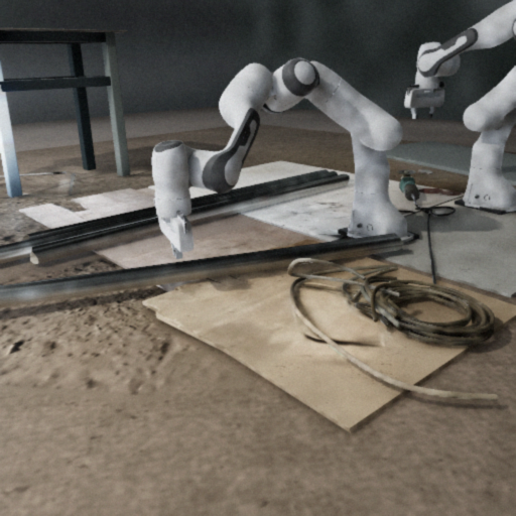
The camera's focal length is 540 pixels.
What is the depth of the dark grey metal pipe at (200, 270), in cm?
143.1
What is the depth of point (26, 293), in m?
1.278
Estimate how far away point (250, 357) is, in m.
1.068
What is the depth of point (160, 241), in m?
1.777
